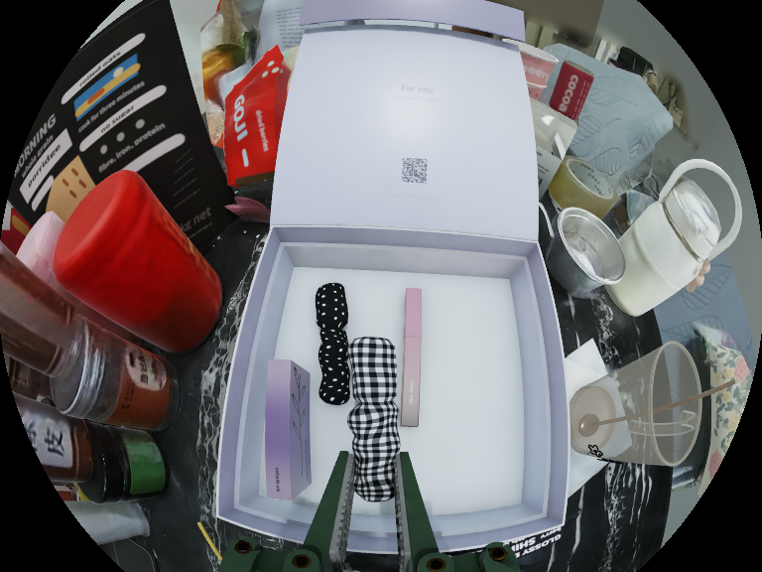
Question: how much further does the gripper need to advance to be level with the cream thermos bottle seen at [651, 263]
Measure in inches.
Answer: About 2 in.

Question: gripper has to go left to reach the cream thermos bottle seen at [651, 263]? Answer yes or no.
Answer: No.

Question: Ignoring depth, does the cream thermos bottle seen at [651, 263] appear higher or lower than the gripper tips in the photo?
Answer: Higher.

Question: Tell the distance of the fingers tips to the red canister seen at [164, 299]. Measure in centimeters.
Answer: About 19 cm.

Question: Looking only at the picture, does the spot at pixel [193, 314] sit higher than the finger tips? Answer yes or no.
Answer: Yes.

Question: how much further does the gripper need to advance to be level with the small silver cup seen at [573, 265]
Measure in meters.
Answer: About 0.08 m.

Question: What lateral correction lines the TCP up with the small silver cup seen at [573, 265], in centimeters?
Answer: Right: 18 cm.

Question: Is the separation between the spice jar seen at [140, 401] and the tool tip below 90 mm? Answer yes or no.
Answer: No.

